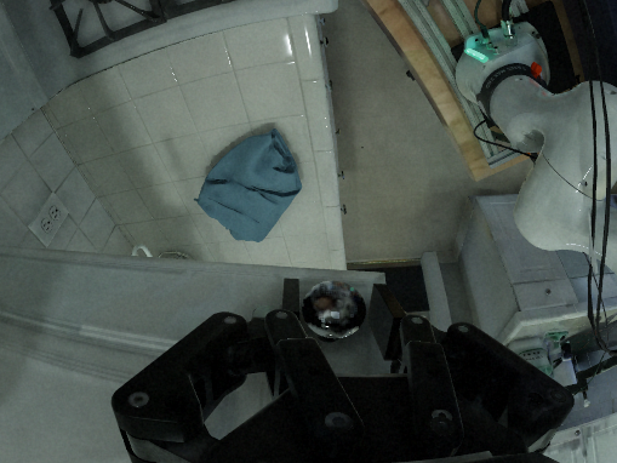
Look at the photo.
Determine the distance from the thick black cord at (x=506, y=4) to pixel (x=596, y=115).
33 cm

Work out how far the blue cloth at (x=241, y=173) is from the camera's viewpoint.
64 cm

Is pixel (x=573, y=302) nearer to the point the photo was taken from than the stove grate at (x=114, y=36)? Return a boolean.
False

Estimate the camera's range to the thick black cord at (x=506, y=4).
43 cm

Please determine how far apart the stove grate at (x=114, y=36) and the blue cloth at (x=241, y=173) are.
38 cm

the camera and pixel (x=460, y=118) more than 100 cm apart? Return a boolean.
False

